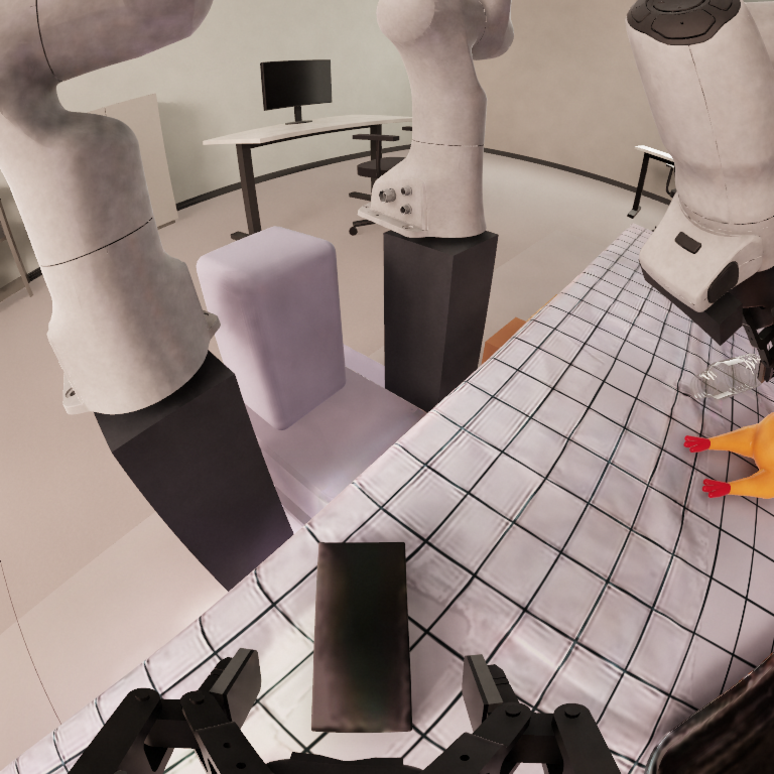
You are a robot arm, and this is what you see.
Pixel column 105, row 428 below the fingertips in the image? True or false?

false

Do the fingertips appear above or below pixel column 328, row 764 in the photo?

above

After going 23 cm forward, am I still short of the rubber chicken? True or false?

false

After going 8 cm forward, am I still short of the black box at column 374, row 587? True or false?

false

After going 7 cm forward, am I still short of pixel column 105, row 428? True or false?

true

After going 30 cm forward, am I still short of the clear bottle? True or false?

false

